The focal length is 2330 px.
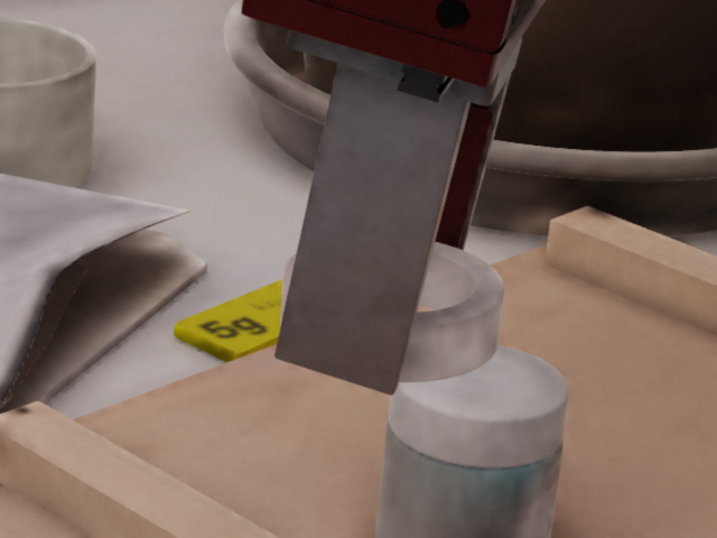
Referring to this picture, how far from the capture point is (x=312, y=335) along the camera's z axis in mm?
452

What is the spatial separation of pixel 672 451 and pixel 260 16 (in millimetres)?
384

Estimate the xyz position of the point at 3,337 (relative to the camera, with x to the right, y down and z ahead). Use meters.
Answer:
(-0.108, 0.021, 0.709)

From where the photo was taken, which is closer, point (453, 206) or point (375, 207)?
point (375, 207)

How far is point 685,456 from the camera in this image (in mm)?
725

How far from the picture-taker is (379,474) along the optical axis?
69.7 cm

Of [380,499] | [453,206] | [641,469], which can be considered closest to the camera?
[453,206]

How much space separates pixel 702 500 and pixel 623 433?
0.045 meters

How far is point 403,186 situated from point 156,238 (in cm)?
42.4

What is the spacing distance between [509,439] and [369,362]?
17.8 centimetres

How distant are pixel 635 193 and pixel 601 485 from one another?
19.7 centimetres

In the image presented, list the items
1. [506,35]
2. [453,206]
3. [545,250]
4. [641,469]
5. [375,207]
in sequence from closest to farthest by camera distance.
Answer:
1. [506,35]
2. [375,207]
3. [453,206]
4. [641,469]
5. [545,250]

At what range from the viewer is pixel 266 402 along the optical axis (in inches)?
28.88

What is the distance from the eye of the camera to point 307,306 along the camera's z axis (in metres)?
0.449

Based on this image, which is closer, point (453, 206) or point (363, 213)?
point (363, 213)

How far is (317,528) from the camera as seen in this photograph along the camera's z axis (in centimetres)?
66.4

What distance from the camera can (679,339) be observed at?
2.642 feet

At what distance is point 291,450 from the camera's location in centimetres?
70.6

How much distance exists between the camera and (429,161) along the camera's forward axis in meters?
0.429

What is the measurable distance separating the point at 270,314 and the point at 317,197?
356 millimetres

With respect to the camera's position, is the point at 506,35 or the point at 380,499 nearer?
the point at 506,35

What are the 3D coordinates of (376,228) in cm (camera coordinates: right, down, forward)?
(0.3, -0.8, 43.8)

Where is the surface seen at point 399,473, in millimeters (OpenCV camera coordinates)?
(11, 56, 638)
